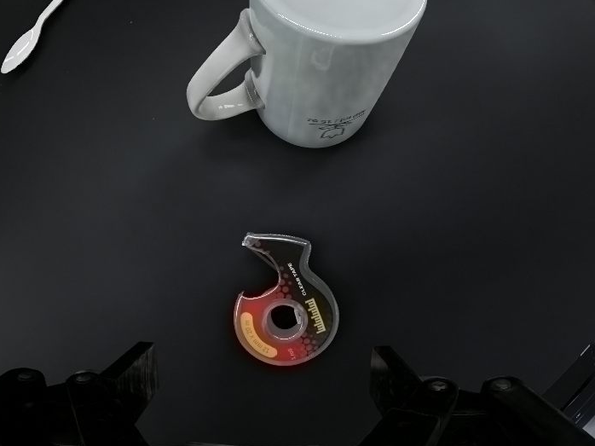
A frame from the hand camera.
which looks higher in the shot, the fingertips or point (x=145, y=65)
In the shot, point (x=145, y=65) appears higher than the fingertips.
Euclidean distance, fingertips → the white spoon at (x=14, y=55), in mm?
Looks like 336 millimeters.
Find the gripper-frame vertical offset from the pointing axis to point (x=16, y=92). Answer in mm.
It's 176 millimeters up.
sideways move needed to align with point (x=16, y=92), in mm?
Estimate: 233 millimeters to the left.
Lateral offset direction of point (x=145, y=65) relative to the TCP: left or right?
Point (x=145, y=65)? left.
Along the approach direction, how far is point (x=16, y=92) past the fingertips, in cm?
About 9.7 centimeters.
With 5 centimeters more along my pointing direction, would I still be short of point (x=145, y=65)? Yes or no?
yes
